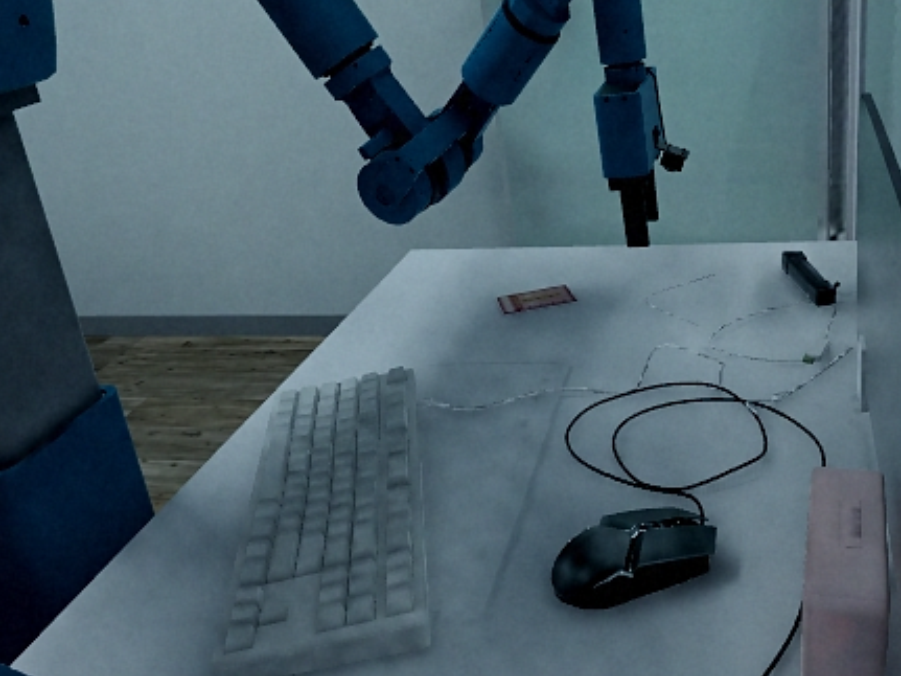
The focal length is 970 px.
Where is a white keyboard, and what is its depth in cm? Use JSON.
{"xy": [358, 494], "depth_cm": 74.7}
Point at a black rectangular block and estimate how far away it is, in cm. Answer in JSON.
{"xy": [795, 264], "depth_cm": 111.7}
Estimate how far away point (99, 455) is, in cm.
80.8
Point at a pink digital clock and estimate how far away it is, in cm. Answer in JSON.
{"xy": [841, 605], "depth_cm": 53.1}
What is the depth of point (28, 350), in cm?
74.5
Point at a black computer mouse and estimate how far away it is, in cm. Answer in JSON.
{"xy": [594, 578], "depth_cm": 64.2}
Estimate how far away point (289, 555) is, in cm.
68.6
